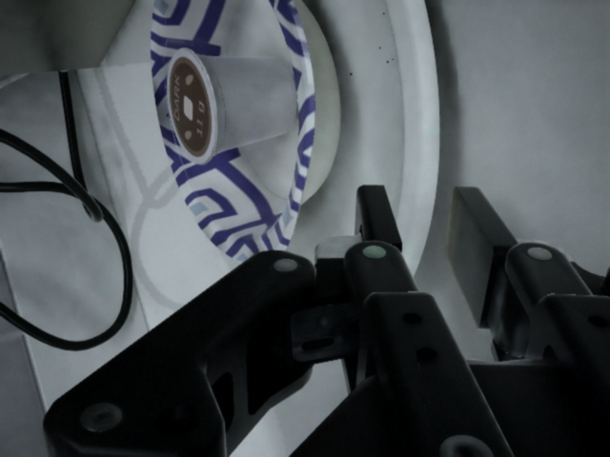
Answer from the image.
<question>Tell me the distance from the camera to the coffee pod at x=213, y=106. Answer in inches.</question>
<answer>9.7 inches</answer>
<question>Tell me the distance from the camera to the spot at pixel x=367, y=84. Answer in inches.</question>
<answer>9.4 inches</answer>
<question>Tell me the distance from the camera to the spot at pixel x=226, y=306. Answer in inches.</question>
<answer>4.2 inches</answer>
